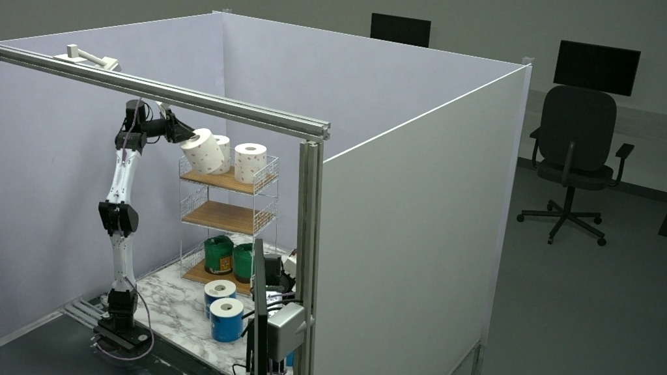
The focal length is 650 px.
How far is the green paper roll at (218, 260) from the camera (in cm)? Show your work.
True size ≈ 15.6 cm
Endpoints: (218, 235), (218, 275)
Size in pixels = 275 − 235 = 40 px
Distance = focal length × true size ÷ size in pixels = 650 × 15.6 ÷ 40 = 253.5 cm
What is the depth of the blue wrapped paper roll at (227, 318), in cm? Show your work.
True size ≈ 14.5 cm
Endpoints: (227, 298), (227, 342)
Size in pixels = 342 − 298 = 44 px
Distance = focal length × true size ÷ size in pixels = 650 × 14.5 ÷ 44 = 214.2 cm
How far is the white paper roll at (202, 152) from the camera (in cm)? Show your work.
True size ≈ 13.7 cm
Endpoints: (193, 136), (214, 171)
Size in pixels = √((214 − 193)² + (171 − 136)²) = 41 px
Distance = focal length × true size ÷ size in pixels = 650 × 13.7 ÷ 41 = 217.2 cm
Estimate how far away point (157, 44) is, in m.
2.34
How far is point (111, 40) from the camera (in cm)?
217.6
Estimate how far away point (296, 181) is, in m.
2.60
